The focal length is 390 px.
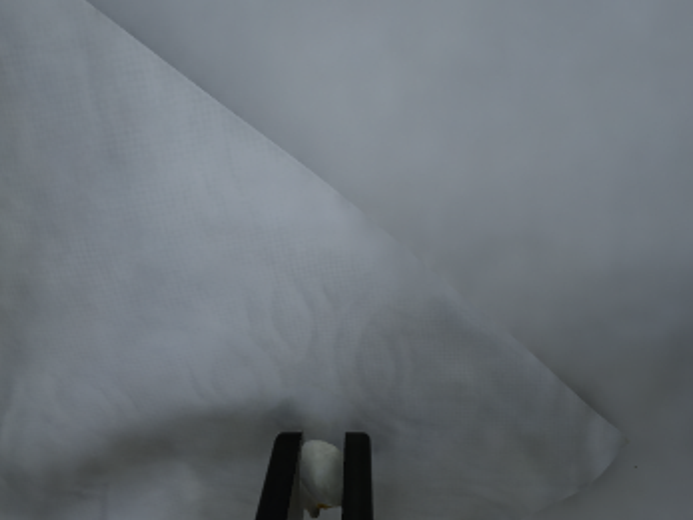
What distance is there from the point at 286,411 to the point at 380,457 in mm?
33

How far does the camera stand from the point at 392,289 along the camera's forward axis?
100 mm

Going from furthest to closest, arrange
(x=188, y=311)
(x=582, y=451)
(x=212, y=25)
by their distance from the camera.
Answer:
1. (x=582, y=451)
2. (x=188, y=311)
3. (x=212, y=25)

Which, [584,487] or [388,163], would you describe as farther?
[584,487]

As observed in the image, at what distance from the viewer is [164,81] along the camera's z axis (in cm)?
7.8

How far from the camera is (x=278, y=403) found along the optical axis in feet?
0.38

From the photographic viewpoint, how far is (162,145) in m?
0.08

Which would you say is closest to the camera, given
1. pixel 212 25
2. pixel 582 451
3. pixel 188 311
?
pixel 212 25

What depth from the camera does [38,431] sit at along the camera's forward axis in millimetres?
112

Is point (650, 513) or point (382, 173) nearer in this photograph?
point (382, 173)

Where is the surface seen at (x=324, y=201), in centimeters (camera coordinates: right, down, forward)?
(-0.5, -1.4, 9.0)

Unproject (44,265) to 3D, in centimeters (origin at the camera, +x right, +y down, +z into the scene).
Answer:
(-6.6, 0.0, 9.0)

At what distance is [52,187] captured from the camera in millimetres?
84

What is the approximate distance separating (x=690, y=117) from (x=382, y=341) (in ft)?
0.29

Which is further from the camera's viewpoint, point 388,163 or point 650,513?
point 650,513

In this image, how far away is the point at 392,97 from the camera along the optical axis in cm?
8.0

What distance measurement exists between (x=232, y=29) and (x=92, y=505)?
0.14 metres

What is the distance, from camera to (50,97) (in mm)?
79

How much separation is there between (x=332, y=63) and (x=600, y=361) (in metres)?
0.10

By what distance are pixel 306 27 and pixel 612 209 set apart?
8.0cm

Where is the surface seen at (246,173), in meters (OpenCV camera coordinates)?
(-0.022, -0.020, 0.085)

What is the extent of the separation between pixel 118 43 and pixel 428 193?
0.234 feet

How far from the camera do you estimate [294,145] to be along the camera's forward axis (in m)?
0.09
